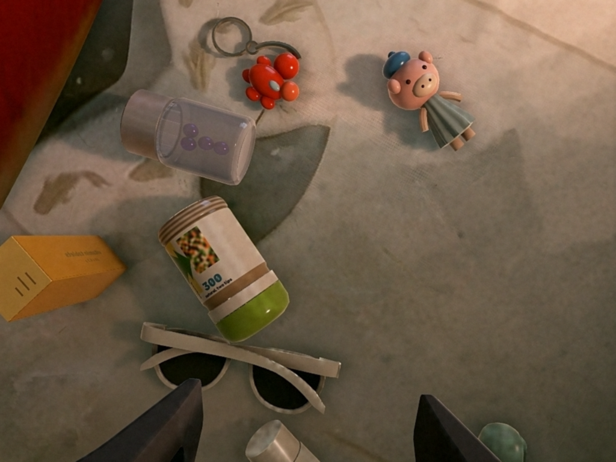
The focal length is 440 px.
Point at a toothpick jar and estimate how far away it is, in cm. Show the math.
Pixel: (218, 237)
Edge pixels: (184, 208), (247, 302)
Size in the image = √((247 − 184)² + (302 − 208)²) = 113 px
Actual size ≈ 6.0 cm
Distance from the camera = focal length × actual size ÷ size in the image = 440 × 6.0 ÷ 113 = 23.4 cm
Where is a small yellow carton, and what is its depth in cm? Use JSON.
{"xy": [71, 275], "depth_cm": 21.6}
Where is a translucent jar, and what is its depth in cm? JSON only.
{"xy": [184, 138], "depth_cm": 23.6}
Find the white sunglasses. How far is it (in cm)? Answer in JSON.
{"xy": [286, 376], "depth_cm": 24.9}
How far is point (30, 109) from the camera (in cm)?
26.2
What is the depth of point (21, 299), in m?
0.199
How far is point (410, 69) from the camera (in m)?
0.246
